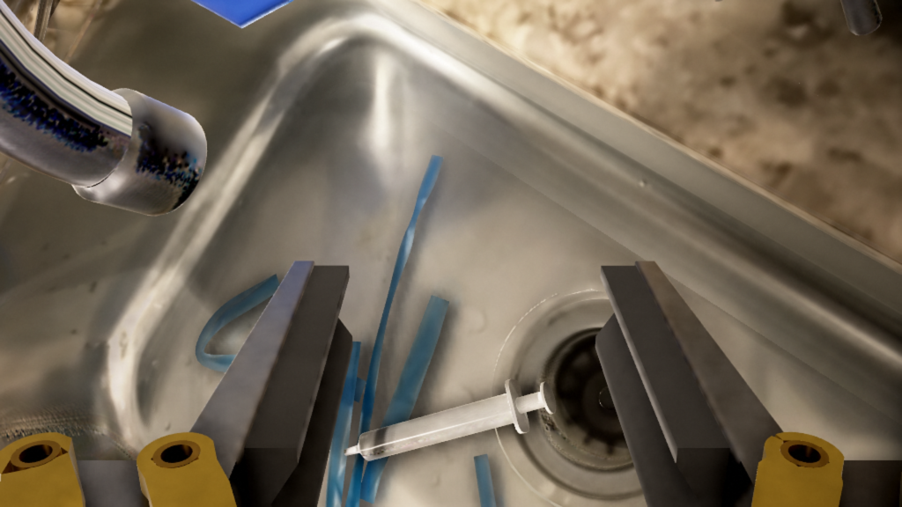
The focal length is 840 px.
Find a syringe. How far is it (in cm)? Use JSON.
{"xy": [475, 417], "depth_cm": 42.4}
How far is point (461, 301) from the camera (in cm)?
46.2
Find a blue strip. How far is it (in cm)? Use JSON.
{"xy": [209, 360], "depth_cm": 51.6}
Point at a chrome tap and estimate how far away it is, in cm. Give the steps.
Pixel: (105, 138)
Edge pixels: (48, 176), (103, 86)
Apparent size = √((103 - 48)² + (176 - 86)²) = 105 px
Actual size ≈ 1.6 cm
Distance = focal length · actual size / apparent size = 840 · 1.6 / 105 = 12.8 cm
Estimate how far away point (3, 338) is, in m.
0.489
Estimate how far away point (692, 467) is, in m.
0.122
